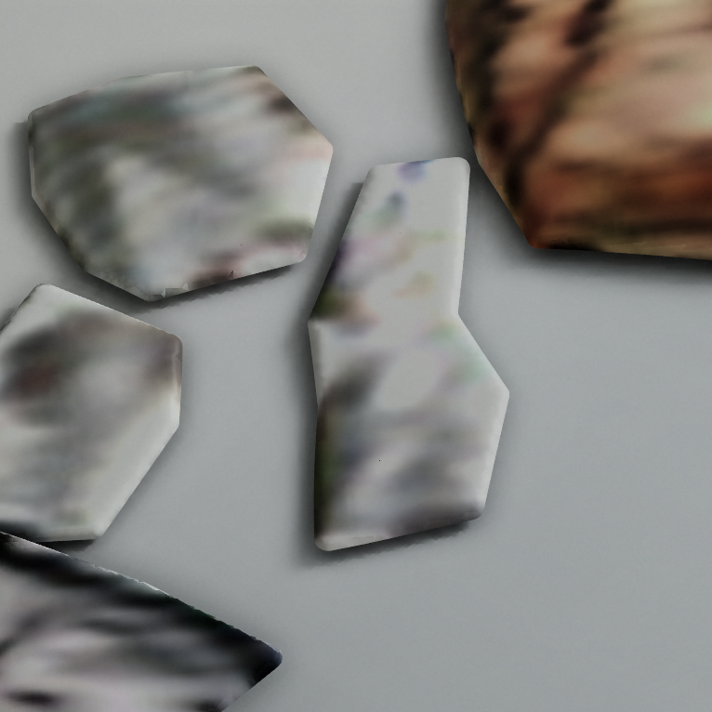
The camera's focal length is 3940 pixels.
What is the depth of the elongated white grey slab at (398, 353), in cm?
122.8
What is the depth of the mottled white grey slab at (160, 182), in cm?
126.4
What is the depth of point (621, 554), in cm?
119.1
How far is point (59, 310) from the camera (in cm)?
123.3
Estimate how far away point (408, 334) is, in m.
1.22
